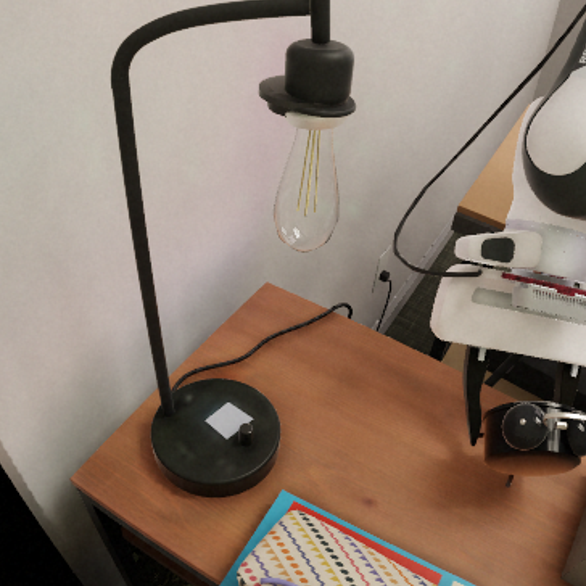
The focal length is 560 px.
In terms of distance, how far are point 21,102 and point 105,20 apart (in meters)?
0.094

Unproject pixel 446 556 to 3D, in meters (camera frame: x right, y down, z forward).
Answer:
(0.142, 0.232, 0.453)

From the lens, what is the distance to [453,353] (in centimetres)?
149.3

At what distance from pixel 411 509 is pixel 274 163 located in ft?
1.493

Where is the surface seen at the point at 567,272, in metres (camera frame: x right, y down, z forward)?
(0.244, -0.026, 0.464)

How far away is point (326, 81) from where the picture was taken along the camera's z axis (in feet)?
0.938

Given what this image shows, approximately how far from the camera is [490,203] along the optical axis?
884mm

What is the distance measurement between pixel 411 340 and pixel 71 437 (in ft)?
4.411

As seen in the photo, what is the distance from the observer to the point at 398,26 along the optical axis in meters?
0.899

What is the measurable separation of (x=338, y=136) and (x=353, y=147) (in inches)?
3.12

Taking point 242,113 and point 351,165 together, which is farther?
point 351,165

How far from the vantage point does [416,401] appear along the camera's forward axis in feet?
1.934

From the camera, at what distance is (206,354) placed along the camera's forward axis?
62.0cm

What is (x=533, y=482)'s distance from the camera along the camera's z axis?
0.519m

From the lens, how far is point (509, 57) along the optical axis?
199.7 centimetres

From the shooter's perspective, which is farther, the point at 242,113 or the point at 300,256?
the point at 300,256

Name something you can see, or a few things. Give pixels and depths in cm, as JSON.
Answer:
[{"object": "black alarm clock", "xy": [565, 432], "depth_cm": 42.2}, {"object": "black desk lamp", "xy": [229, 433], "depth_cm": 50.6}]
